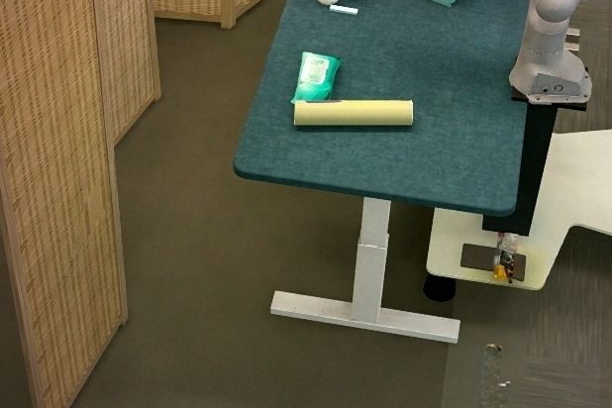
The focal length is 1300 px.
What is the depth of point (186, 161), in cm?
429.1
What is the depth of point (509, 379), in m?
3.770
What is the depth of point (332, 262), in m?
4.031
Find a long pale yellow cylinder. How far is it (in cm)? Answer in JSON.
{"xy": [349, 110], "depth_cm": 333.5}
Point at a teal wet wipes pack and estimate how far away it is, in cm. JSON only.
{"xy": [323, 75], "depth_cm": 342.5}
